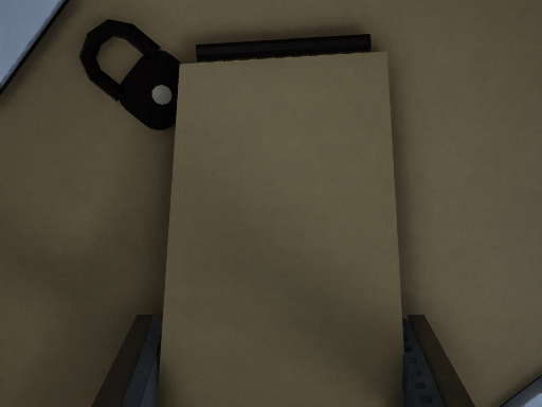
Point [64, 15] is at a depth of 11.5 centimeters.
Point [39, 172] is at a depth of 12.8 centimeters.
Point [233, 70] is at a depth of 11.6 centimeters.
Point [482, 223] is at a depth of 13.4 centimeters.
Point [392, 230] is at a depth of 12.0 centimeters.
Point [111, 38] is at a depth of 11.7 centimeters.
